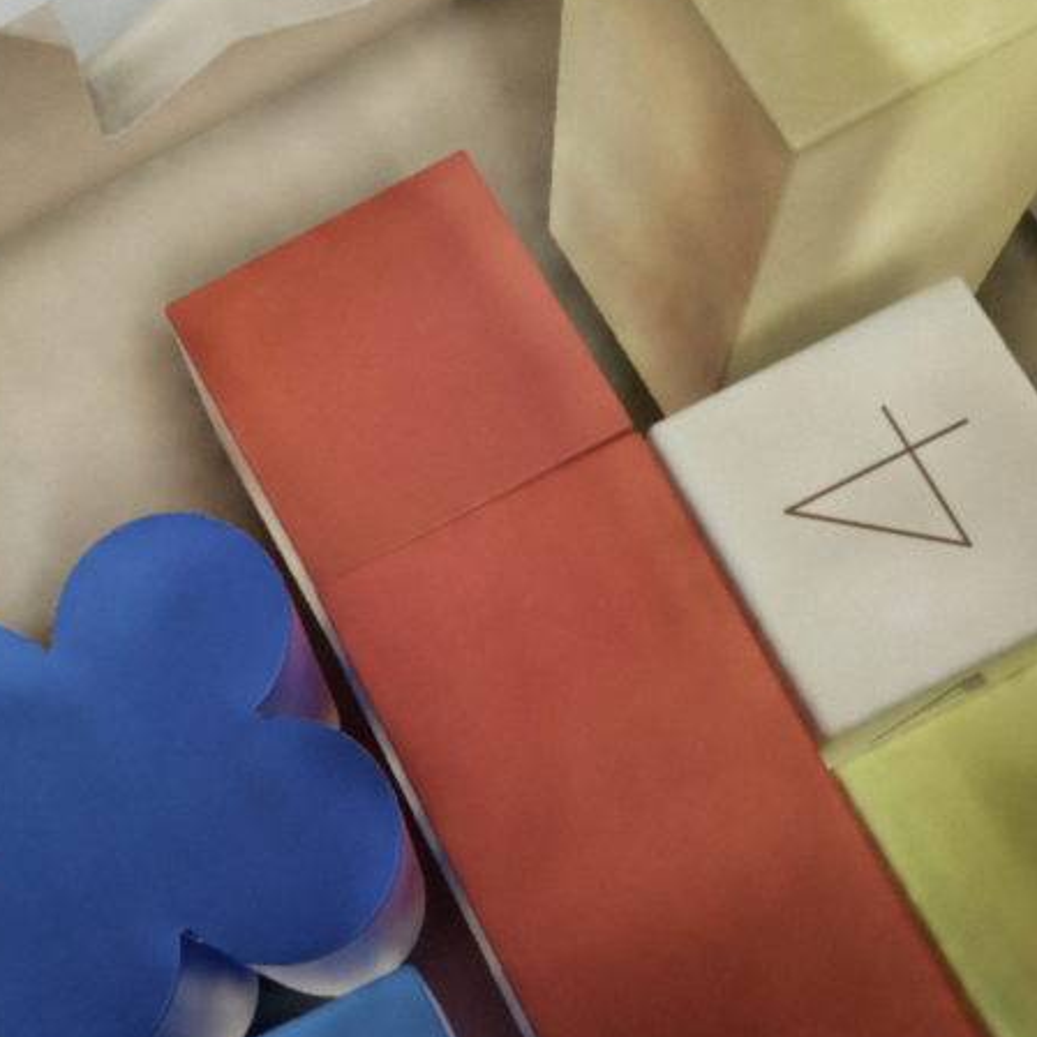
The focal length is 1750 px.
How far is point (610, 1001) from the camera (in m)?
0.132
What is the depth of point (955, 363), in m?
0.140
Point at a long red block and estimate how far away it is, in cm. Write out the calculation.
Location: (654, 744)
Opposite edges: (473, 933), (822, 761)
Apparent size = √((822 − 473)² + (933 − 761)²) = 389 px
Actual size ≈ 3.0 cm
Depth = focal length × actual size ÷ apparent size = 1750 × 3.0 ÷ 389 = 13.5 cm
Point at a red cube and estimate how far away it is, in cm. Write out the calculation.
Location: (391, 414)
Opposite edges: (244, 482), (561, 309)
Apparent size = √((561 − 244)² + (482 − 309)²) = 361 px
Actual size ≈ 3.0 cm
Depth = focal length × actual size ÷ apparent size = 1750 × 3.0 ÷ 361 = 14.5 cm
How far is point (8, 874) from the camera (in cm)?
12.6
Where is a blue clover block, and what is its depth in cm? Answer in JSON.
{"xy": [70, 788], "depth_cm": 12.7}
